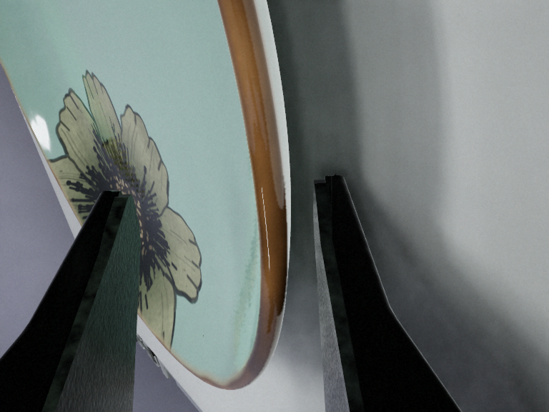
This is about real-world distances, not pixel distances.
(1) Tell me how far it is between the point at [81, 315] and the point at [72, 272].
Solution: Looks like 8 mm.
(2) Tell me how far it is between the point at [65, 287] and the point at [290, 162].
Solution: Looks like 53 mm.
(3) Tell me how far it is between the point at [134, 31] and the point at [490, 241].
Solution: Looks like 95 mm.
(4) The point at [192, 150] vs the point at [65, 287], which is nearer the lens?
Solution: the point at [65, 287]
